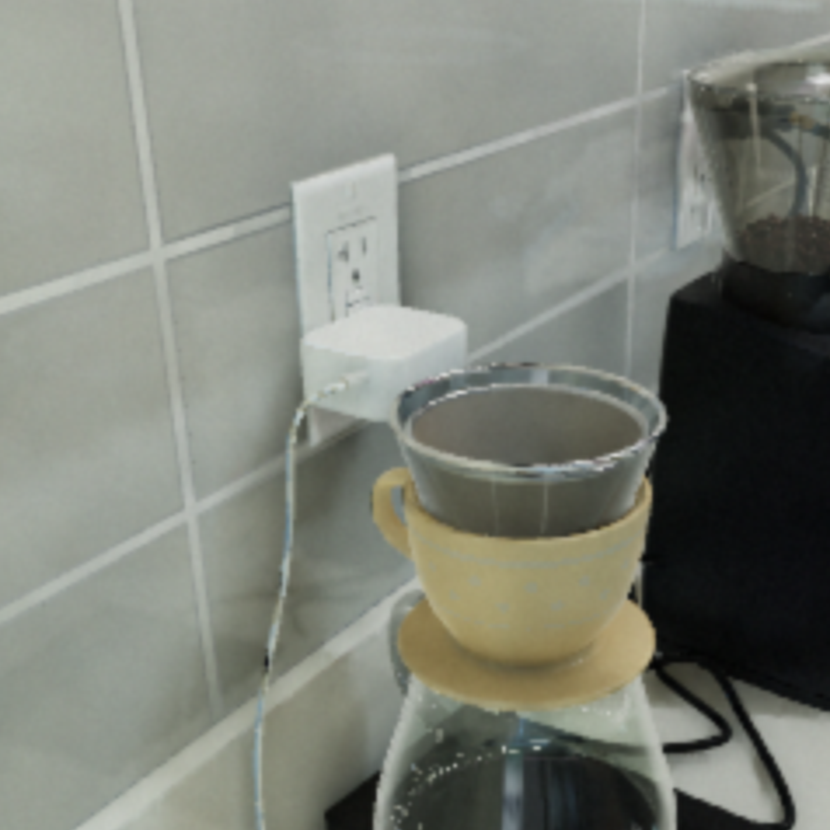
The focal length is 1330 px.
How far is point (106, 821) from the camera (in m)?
0.517
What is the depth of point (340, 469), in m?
0.611
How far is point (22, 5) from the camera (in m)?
0.407
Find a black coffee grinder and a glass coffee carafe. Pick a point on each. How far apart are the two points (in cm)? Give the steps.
Black coffee grinder: at (807, 462), depth ≈ 71.7 cm
Glass coffee carafe: at (542, 807), depth ≈ 54.6 cm
Offset across the image ≈ 20.9 cm
Depth offset = 71.7 - 54.6 = 17.1 cm
Straight-line distance = √(offset across the image² + depth offset²) = √(20.9² + 17.1²) = 27.0 cm
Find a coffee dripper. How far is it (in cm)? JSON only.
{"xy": [521, 639], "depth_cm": 52.5}
